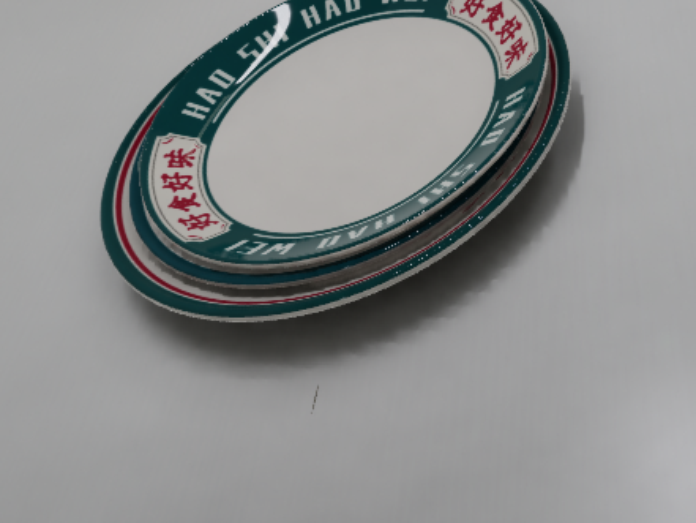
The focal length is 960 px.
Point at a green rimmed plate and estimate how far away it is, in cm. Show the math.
Location: (352, 163)
Edge pixels: (148, 213), (541, 16)
Apparent span = sqrt((541 - 148)**2 + (213 - 16)**2) = 440 px
True span ~ 17.8 cm
Distance from the camera = focal length * true span / apparent span = 960 * 17.8 / 440 = 38.8 cm
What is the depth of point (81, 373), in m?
0.369
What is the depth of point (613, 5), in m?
0.443
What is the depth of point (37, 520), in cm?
32.5
